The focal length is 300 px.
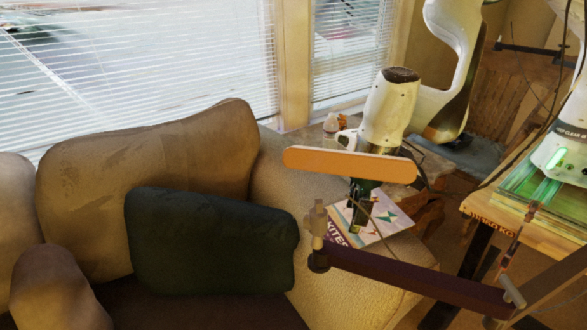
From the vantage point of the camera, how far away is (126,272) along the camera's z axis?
904 millimetres

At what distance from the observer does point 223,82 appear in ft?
4.284

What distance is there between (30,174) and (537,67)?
210.4 cm

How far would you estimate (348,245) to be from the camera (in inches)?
27.73

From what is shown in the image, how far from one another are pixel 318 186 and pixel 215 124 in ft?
1.282

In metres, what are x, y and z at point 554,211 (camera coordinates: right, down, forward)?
(0.627, 0.112, 0.699)

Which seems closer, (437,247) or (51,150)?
(51,150)

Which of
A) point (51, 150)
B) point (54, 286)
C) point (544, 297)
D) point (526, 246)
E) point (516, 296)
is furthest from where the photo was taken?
point (526, 246)

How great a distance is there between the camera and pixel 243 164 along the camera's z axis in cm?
99.8

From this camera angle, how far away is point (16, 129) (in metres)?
1.023

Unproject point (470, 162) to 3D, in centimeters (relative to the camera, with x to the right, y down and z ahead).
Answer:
(85.3, -1.1, 141.2)

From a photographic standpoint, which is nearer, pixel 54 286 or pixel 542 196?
pixel 54 286

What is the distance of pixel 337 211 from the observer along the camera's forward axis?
79.3 centimetres

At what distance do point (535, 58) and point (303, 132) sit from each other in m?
1.222

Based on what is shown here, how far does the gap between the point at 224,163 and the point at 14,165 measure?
21.51 inches

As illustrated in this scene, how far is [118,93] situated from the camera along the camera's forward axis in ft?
3.670

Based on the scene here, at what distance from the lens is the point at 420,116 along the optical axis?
1.846 ft
